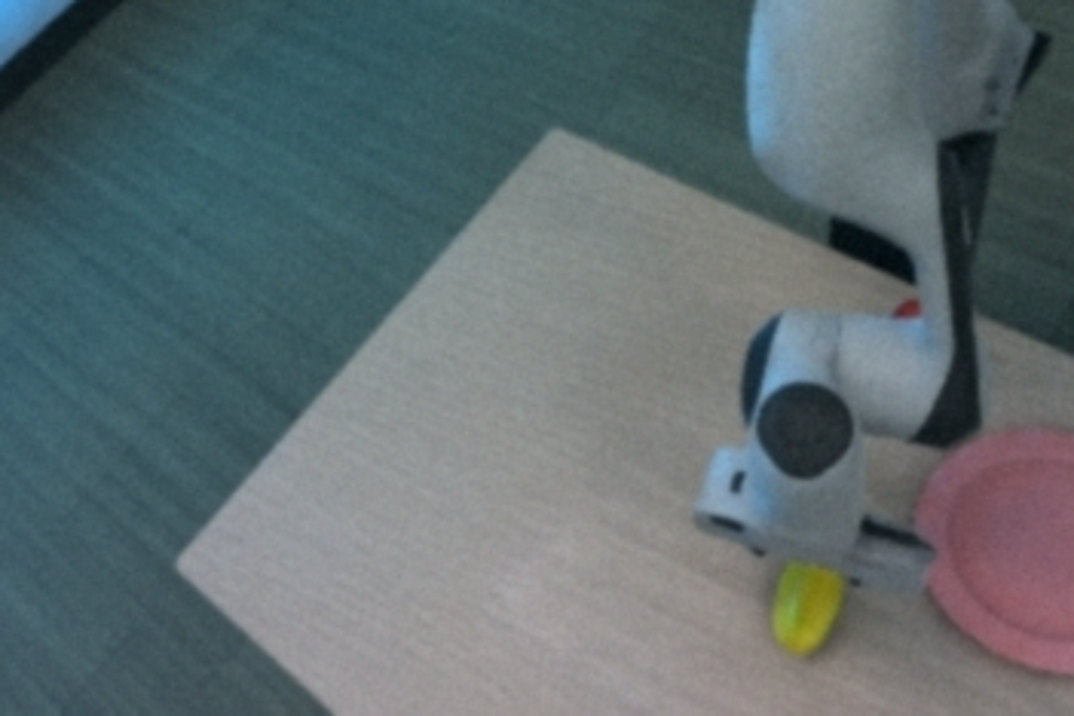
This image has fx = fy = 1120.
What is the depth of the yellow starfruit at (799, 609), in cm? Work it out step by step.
Physical span ≈ 5.8 cm
Edge pixels: (774, 604), (835, 616)
Apparent span = sqrt((835 - 774)^2 + (616 - 604)^2) = 62 px
Distance from the camera = focal length * physical span / apparent span = 1120 * 5.8 / 62 = 104.8 cm
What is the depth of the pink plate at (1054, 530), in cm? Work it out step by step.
Physical span ≈ 24.3 cm
Edge pixels: (1055, 432), (1055, 672)
Apparent span = 672 - 432 = 240 px
Distance from the camera = focal length * physical span / apparent span = 1120 * 24.3 / 240 = 113.4 cm
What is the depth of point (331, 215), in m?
2.520
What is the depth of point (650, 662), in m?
1.146
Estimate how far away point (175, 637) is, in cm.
204.8
